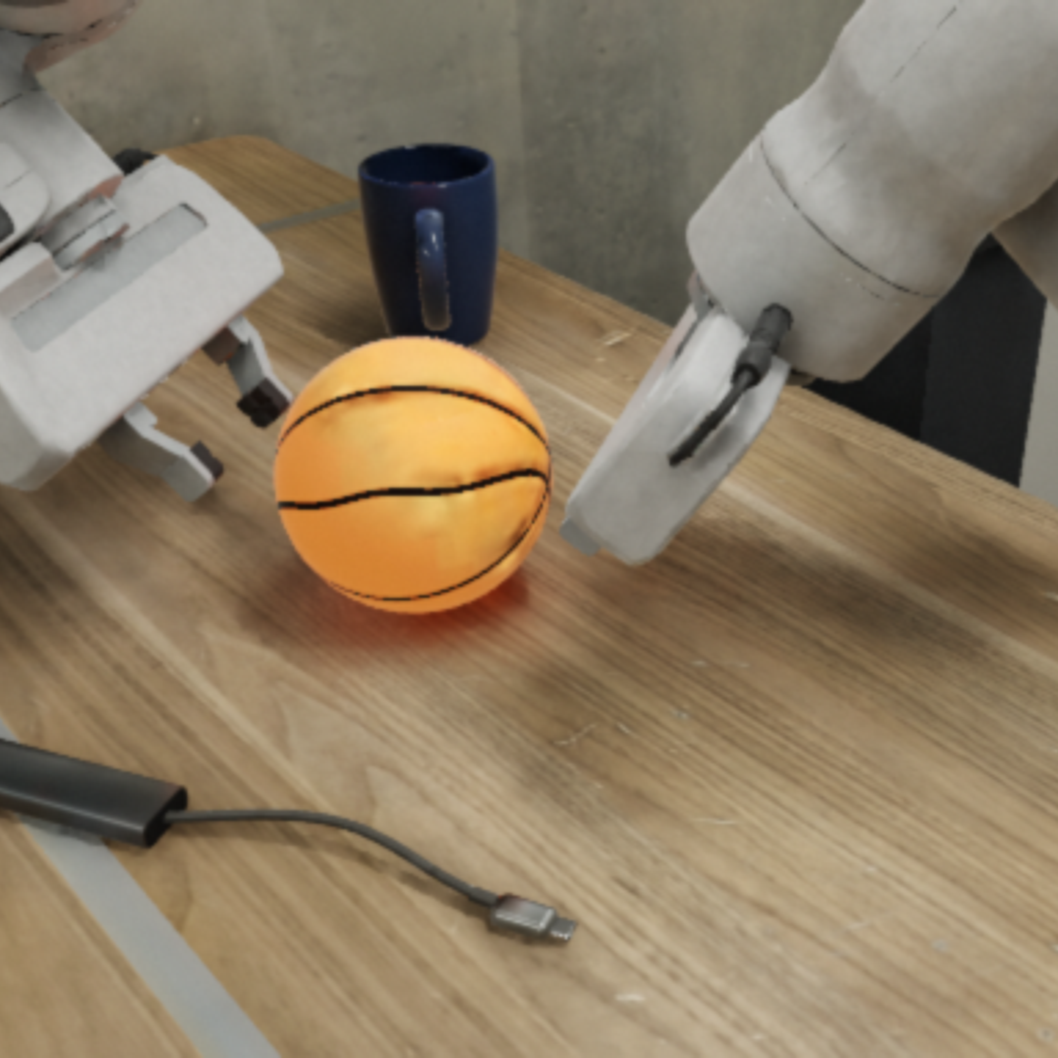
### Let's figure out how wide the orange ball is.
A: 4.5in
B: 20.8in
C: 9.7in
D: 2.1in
A

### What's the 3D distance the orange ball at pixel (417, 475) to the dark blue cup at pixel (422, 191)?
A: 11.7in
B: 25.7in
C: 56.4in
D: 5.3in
A

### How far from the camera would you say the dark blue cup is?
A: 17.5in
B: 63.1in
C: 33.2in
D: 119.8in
C

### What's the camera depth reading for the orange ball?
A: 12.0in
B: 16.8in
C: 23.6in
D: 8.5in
C

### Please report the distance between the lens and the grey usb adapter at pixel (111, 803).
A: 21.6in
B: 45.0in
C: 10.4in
A

